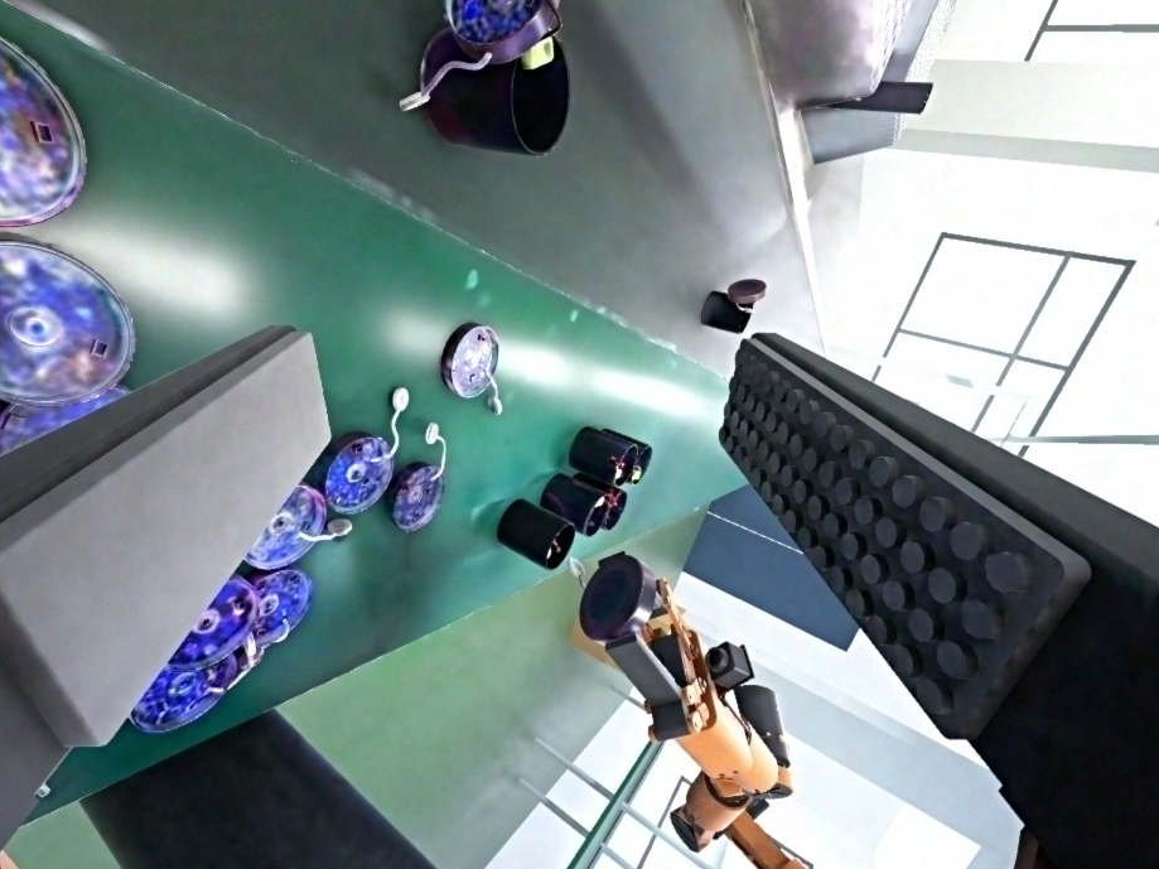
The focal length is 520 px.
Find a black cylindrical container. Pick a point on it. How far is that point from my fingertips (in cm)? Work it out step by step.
Where the fingertips would meet: at (524, 368), depth ≈ 10.5 cm
Black cylindrical container: at (522, 520), depth ≈ 59.5 cm
Ahead = object depth − fingertip depth = 59.5 − 10.5 = 49.0 cm
Right of the fingertips ≈ -1.0 cm
Down from the fingertips ≈ 6.4 cm
Straight-line distance = √(ahead² + right² + down²) = √(49.0² + (-1.0)² + 6.4²) = 49.4 cm
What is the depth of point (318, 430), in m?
0.092
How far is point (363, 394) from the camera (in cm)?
36.8
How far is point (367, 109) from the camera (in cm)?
30.0
